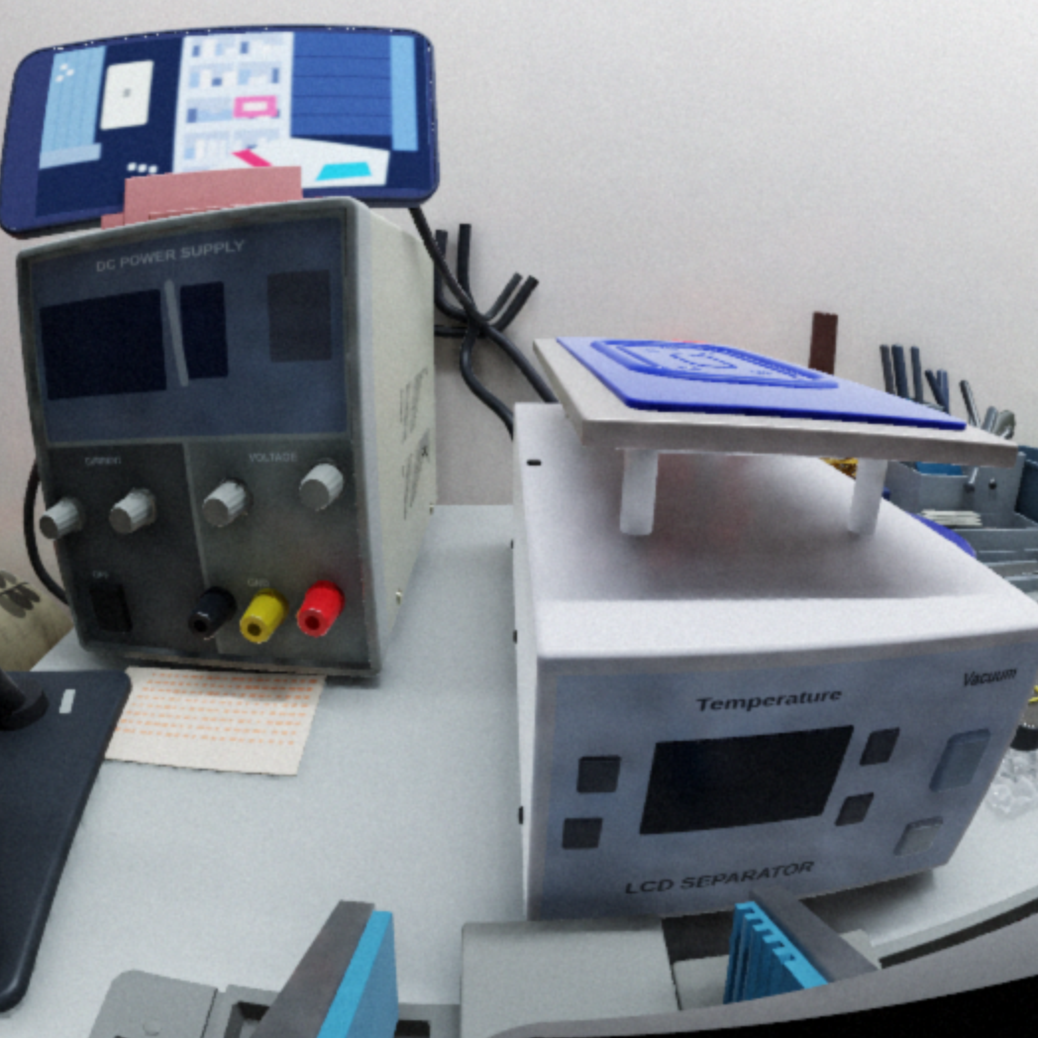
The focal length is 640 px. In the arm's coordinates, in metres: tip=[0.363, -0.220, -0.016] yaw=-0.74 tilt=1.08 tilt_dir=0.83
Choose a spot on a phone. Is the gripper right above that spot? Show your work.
Phone: at (296, 90)
Where the gripper would land: (561, 995)
Offset right in the image ≈ -0.087 m
Offset up in the image ≈ 0.179 m
Image right, in the arm's axes = (cos(yaw), sin(yaw)) = (cos(-0.74), sin(-0.74)) = (0.738, -0.674)
Image up, in the arm's axes = (-sin(yaw), cos(yaw)) = (0.674, 0.738)
Move = offset right * image right + offset up * image up = -0.087 * (0.738, -0.674) + 0.179 * (0.674, 0.738) = (0.056, 0.191) m
Target = tip + move = (0.363, -0.220) + (0.056, 0.191) = (0.419, -0.029) m
Length of the move = sqrt(0.056^2 + 0.191^2) = 0.199 m
Lined up (within 0.02 m)? 0.199 >= 0.02, so no
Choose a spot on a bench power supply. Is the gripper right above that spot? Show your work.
Bench power supply: at (171, 496)
Where the gripper would land: (561, 995)
Offset right in the image ≈ -0.114 m
Offset up in the image ≈ 0.121 m
Image right, in the arm's axes = (cos(yaw), sin(yaw)) = (cos(-0.74), sin(-0.74)) = (0.738, -0.674)
Image up, in the arm's axes = (-sin(yaw), cos(yaw)) = (0.674, 0.738)
Move = offset right * image right + offset up * image up = -0.114 * (0.738, -0.674) + 0.121 * (0.674, 0.738) = (-0.003, 0.166) m
Target = tip + move = (0.363, -0.220) + (-0.003, 0.166) = (0.360, -0.054) m
Length of the move = sqrt((-0.003)^2 + 0.166^2) = 0.166 m
Lined up (within 0.02 m)? 0.166 >= 0.02, so no
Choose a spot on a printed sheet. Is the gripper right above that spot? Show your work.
Printed sheet: at (226, 737)
Where the gripper would land: (561, 995)
Offset right in the image ≈ -0.091 m
Offset up in the image ≈ 0.083 m
Image right, in the arm's axes = (cos(yaw), sin(yaw)) = (cos(-0.74), sin(-0.74)) = (0.738, -0.674)
Image up, in the arm's axes = (-sin(yaw), cos(yaw)) = (0.674, 0.738)
Move = offset right * image right + offset up * image up = -0.091 * (0.738, -0.674) + 0.083 * (0.674, 0.738) = (-0.011, 0.123) m
Target = tip + move = (0.363, -0.220) + (-0.011, 0.123) = (0.352, -0.097) m
Length of the move = sqrt((-0.011)^2 + 0.123^2) = 0.123 m
Lined up (within 0.02 m)? 0.123 >= 0.02, so no
